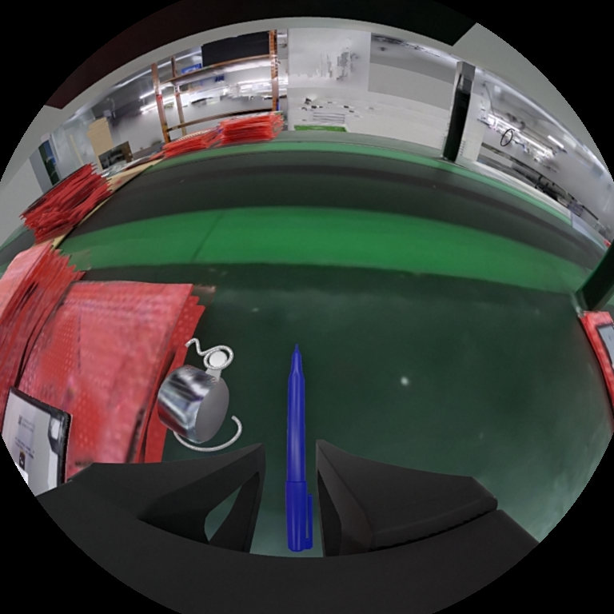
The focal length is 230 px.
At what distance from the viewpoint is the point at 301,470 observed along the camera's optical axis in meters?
0.105

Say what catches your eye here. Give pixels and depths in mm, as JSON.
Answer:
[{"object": "blue marker pen", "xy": [297, 415], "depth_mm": 125}, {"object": "silver metal cylinder", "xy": [186, 410], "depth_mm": 95}]

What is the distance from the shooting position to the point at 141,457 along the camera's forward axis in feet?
0.298

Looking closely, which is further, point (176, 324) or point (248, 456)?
point (176, 324)

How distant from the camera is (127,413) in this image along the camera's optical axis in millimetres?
99

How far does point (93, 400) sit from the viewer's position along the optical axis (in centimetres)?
9.9

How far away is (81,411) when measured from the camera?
9.2 centimetres

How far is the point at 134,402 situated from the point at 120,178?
0.920 m

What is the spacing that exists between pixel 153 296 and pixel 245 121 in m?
0.812

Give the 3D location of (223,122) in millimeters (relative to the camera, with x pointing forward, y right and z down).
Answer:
(619, -313, -689)

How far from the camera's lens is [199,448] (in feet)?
0.368

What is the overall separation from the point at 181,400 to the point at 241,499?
0.059 metres

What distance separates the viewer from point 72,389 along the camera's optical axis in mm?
100

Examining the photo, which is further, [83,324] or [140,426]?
[83,324]

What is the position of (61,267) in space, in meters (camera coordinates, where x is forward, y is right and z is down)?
(0.186, -0.349, -0.056)

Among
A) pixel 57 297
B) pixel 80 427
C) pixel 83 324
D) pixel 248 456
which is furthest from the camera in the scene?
pixel 57 297

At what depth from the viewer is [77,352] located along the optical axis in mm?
120

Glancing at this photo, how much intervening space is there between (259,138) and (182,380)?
87.3 centimetres
